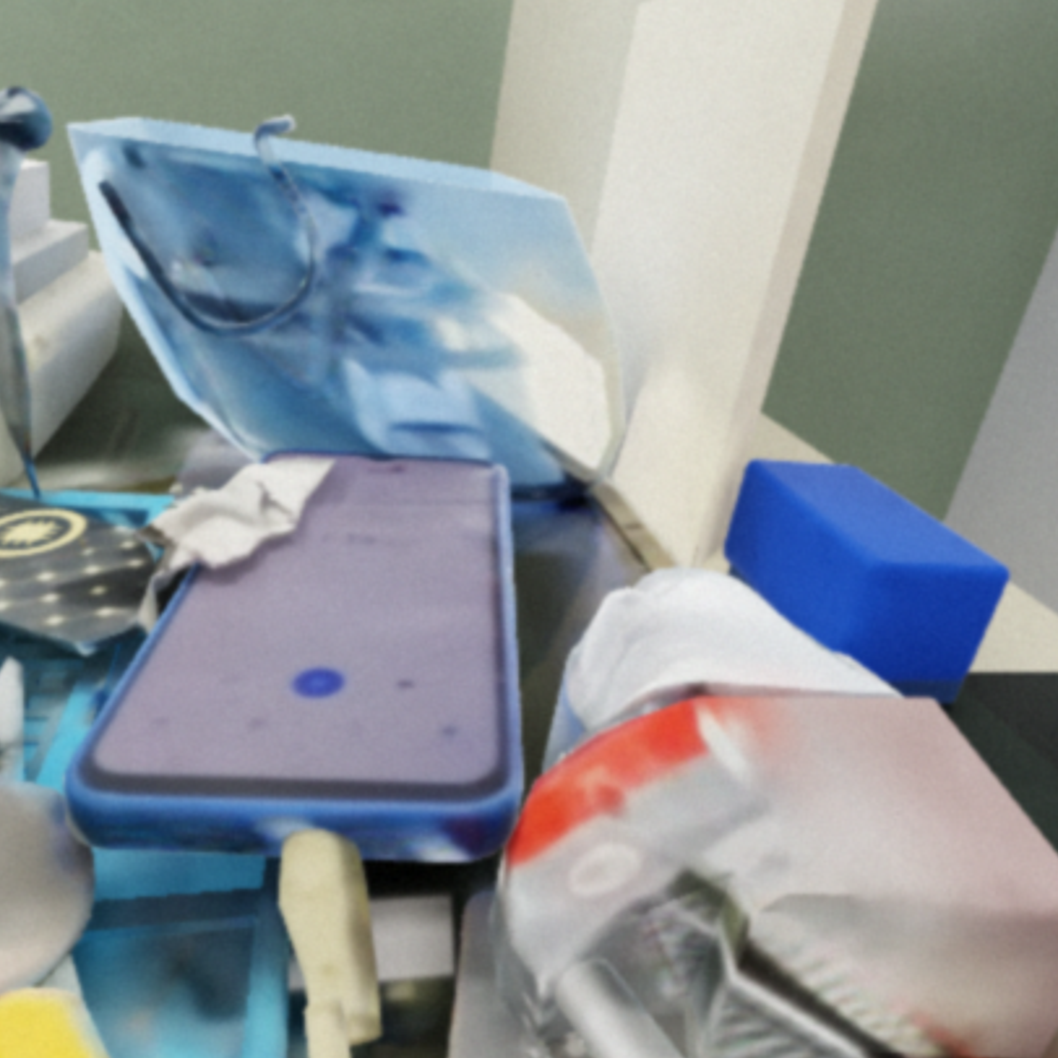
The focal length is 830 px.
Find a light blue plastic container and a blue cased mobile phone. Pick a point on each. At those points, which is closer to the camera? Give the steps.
Light blue plastic container: at (306, 259), depth ≈ 27.5 cm
Blue cased mobile phone: at (347, 608), depth ≈ 19.5 cm
Depths: 19.5 < 27.5
Closer: blue cased mobile phone
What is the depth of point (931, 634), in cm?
23.4
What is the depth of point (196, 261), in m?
0.269
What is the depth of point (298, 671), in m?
0.172
